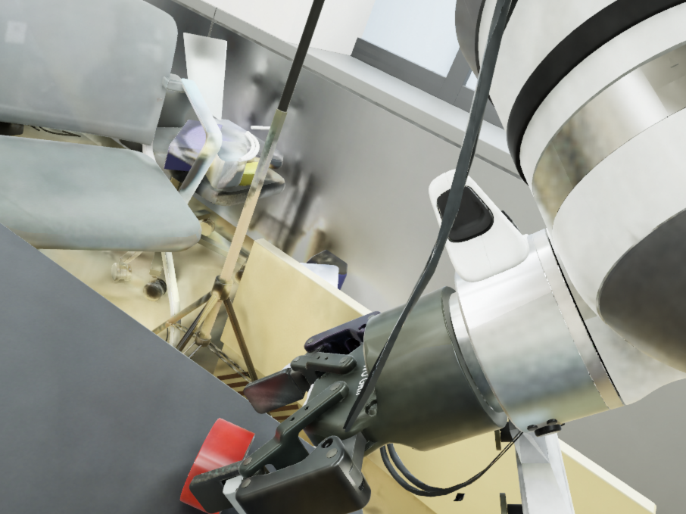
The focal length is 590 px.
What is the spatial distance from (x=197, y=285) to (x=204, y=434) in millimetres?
1582

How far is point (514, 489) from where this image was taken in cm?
114.2

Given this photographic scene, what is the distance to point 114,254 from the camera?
1911 millimetres

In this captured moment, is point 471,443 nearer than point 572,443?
Yes

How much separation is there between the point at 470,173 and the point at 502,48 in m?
1.546

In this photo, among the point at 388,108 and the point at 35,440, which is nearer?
the point at 35,440

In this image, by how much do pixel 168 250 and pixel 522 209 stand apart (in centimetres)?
97.2

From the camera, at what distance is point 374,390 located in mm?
292

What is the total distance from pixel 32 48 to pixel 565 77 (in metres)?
1.428

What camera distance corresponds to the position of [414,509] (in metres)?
1.280

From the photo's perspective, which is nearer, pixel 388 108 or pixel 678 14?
pixel 678 14

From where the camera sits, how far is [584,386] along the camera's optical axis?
0.247 metres

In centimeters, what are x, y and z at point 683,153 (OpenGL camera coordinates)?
(8.6, 2.6, -15.1)

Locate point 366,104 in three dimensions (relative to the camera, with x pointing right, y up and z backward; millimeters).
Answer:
(73, 483, -1862)

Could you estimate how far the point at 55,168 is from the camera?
4.245 feet

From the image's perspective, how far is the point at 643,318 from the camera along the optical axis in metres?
0.170

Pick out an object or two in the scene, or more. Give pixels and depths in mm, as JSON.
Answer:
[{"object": "grey chair", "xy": [27, 73], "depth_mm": 1330}]

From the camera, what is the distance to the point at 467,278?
27.1cm
